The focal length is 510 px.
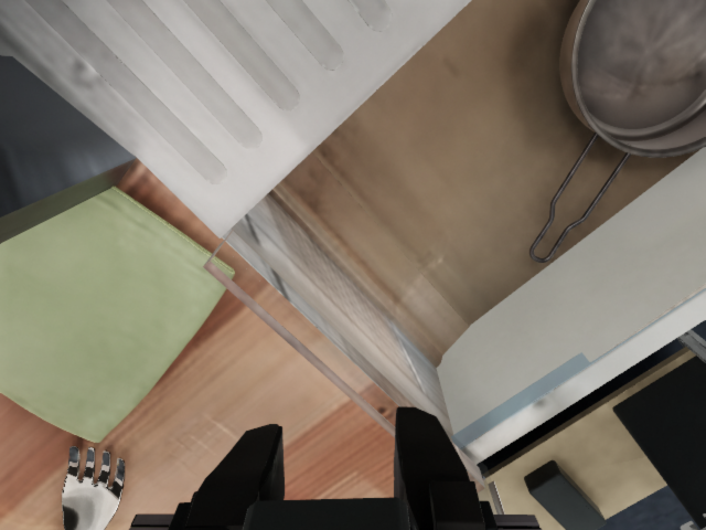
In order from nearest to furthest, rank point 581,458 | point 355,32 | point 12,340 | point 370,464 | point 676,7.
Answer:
point 355,32 < point 12,340 < point 370,464 < point 676,7 < point 581,458

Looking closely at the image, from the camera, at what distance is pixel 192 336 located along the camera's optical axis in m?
0.198

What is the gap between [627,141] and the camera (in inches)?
10.50

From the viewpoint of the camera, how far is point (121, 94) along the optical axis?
16.9 centimetres

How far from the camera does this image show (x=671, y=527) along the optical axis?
3.237 feet

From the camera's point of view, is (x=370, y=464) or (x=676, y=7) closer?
(x=370, y=464)

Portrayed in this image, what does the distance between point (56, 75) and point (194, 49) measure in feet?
0.155

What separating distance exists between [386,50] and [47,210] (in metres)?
0.111

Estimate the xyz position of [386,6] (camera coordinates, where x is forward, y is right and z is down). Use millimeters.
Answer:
(159, 11, -81)

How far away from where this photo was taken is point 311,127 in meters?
0.173

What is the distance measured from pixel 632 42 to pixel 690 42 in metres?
0.029

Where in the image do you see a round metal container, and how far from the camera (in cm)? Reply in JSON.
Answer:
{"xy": [616, 59], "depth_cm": 25.7}

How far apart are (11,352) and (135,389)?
0.050m

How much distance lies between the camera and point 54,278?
189 millimetres

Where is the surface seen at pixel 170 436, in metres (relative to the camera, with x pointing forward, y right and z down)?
(0.223, -0.080, 0.076)

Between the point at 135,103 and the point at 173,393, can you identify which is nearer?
the point at 135,103

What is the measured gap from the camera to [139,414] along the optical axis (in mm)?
219

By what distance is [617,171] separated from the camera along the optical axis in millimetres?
251

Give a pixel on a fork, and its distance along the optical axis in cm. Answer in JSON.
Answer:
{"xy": [82, 511], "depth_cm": 23.1}
